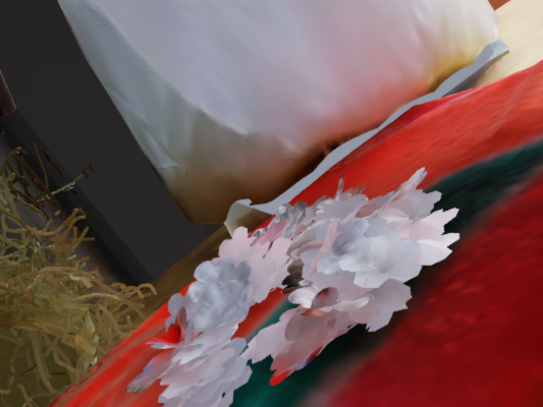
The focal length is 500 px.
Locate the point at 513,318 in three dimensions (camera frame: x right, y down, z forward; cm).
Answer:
(4.8, 2.3, 9.6)

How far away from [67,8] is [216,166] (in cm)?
11.4

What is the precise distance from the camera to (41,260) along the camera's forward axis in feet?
0.903

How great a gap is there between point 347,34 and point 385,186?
10.3 cm

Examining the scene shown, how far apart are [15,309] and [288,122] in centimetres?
17.0

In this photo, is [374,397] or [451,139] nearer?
[374,397]

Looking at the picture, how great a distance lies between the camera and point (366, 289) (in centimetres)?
12.5

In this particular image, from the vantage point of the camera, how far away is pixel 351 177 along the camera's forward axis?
0.256 metres

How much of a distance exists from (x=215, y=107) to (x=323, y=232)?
0.152m

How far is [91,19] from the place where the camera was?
25.6cm

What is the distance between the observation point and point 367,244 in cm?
13.5

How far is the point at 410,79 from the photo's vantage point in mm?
298

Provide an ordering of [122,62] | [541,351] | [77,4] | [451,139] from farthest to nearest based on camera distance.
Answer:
1. [122,62]
2. [77,4]
3. [451,139]
4. [541,351]

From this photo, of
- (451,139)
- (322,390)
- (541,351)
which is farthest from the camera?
(451,139)

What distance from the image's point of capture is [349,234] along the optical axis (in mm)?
143

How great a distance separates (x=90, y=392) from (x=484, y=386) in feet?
0.586

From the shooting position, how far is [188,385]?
0.442 feet

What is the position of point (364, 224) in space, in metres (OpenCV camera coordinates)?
(0.026, 0.006, 0.142)

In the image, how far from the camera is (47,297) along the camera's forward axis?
0.273 metres

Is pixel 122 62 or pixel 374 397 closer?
pixel 374 397

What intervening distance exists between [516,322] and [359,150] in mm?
211

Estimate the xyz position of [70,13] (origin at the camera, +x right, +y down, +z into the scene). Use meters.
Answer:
(-0.105, -0.099, 0.266)

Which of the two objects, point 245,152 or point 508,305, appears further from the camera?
point 245,152
